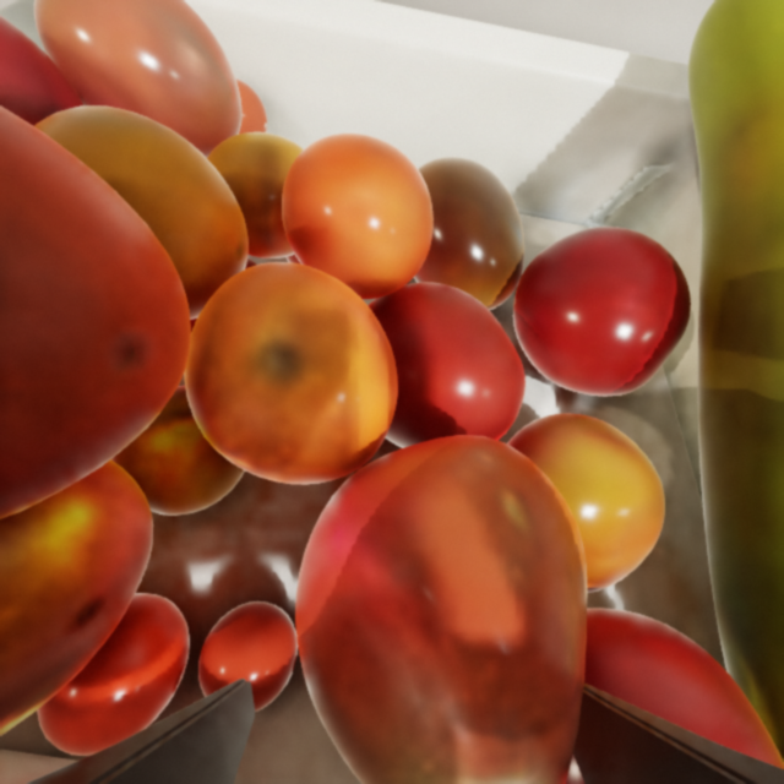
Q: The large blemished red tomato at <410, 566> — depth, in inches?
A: 2.4 in.
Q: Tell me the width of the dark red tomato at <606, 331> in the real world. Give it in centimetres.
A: 7.5 cm.
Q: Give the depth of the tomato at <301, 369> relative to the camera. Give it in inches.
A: 3.2 in.
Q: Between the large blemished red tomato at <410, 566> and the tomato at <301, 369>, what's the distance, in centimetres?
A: 4.7 cm.
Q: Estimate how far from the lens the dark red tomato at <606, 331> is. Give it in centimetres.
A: 15.3 cm.
